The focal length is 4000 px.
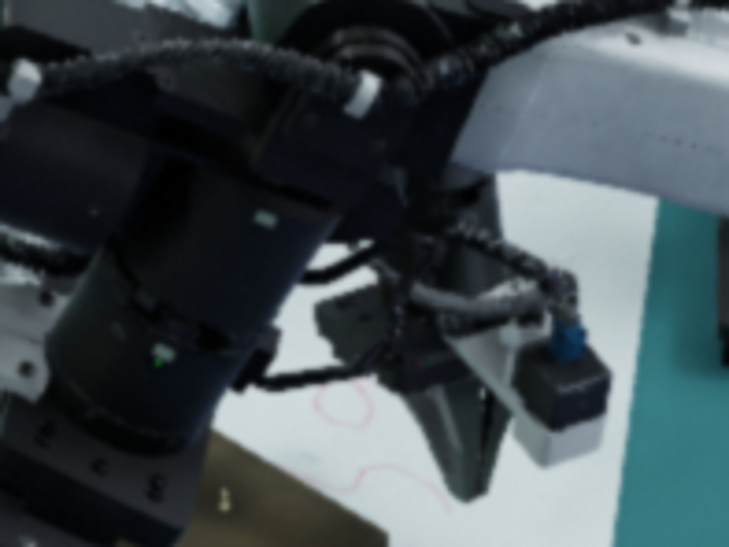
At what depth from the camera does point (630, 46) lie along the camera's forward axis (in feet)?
3.861

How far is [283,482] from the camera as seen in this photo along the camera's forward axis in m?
1.791

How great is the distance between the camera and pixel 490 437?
176.5 cm

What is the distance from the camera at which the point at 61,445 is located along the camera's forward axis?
122.4cm

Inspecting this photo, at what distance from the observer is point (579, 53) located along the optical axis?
46.00 inches

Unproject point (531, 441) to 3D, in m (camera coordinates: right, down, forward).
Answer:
(0.070, 0.071, 1.685)

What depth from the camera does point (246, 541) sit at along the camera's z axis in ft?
5.766

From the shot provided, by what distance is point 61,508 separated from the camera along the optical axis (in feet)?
4.008

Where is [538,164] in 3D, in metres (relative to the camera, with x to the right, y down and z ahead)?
(0.052, -0.032, 1.188)

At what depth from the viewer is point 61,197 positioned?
1172 millimetres

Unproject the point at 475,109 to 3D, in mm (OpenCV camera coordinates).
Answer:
(32, -48, 1169)

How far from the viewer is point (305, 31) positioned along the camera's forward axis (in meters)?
1.144
